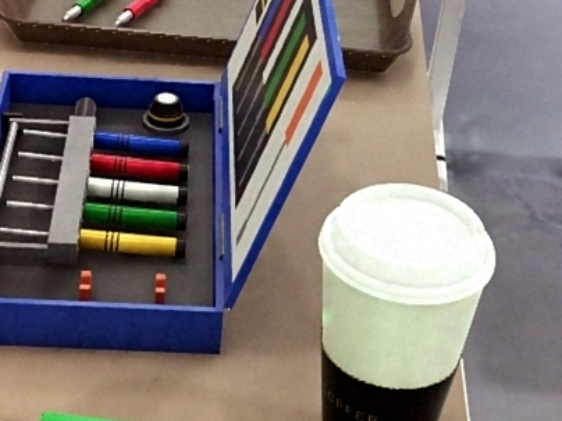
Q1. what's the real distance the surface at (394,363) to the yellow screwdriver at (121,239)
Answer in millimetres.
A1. 286

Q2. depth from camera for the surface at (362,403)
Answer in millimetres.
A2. 740

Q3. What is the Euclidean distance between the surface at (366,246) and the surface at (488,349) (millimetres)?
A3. 1701

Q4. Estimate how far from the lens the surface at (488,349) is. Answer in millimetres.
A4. 2349

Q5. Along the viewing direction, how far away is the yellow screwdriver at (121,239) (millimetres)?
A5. 937

